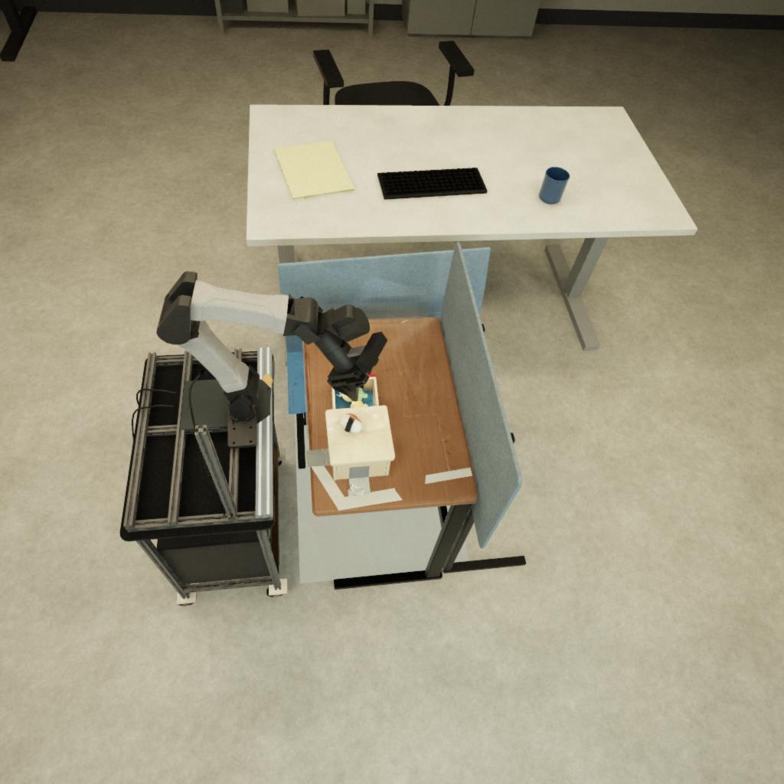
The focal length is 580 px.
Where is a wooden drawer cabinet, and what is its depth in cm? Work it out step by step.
Location: (375, 445)
Endpoints: (347, 408), (353, 495)
Apparent size = √((353 - 347)² + (495 - 408)²) = 87 px
Physical size ≈ 21.1 cm
Depth = focal length × physical size / apparent size = 580 × 21.1 / 87 = 140.7 cm
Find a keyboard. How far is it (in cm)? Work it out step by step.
Location: (428, 184)
Endpoints: (380, 186), (483, 180)
Apparent size = √((483 - 380)² + (186 - 180)²) = 103 px
Physical size ≈ 35.6 cm
Depth = focal length × physical size / apparent size = 580 × 35.6 / 103 = 200.5 cm
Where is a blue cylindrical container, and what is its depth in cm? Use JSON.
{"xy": [556, 177], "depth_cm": 198.0}
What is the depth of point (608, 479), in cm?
222.4
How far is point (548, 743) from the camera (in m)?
1.713
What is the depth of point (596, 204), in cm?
200.8
